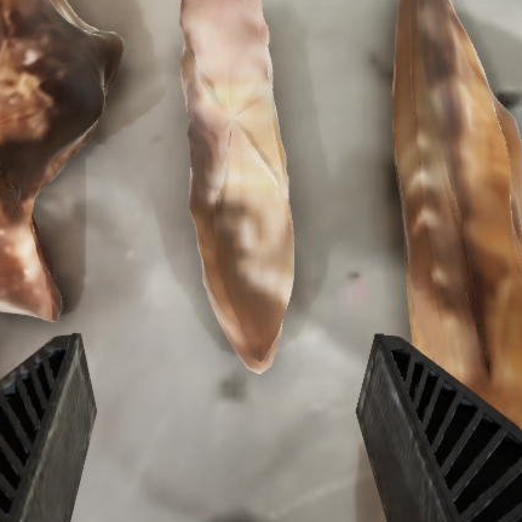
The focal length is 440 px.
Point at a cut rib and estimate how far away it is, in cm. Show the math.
Location: (237, 93)
Edge pixels: (191, 166), (286, 157)
Apparent span = sqrt((286 - 191)^2 + (166 - 157)^2) = 95 px
Physical span ≈ 4.0 cm
Distance from the camera = focal length * physical span / apparent span = 440 * 4.0 / 95 = 18.5 cm
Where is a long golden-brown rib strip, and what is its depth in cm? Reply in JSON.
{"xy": [448, 268], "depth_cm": 16.9}
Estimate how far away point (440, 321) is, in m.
0.17
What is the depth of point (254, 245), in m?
0.17
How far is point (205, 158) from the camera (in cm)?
17.7
